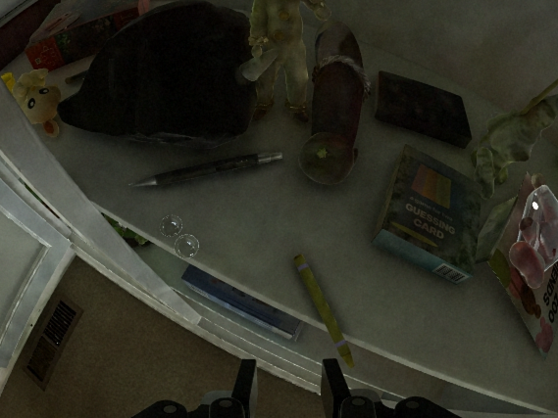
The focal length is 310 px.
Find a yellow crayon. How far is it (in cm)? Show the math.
Location: (319, 299)
Opposite edges: (296, 255), (352, 367)
Span in pixels = sqrt((352 - 296)^2 + (367 - 255)^2) = 125 px
True span ≈ 9.1 cm
Depth = focal length * true span / span in pixels = 310 * 9.1 / 125 = 22.6 cm
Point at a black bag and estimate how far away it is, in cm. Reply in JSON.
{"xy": [135, 93], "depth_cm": 21.4}
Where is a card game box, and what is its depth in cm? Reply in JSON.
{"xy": [424, 233], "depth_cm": 21.7}
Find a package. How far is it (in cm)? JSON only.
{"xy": [517, 249], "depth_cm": 20.1}
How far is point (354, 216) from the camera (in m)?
0.251
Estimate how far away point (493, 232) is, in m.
0.227
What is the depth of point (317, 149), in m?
0.228
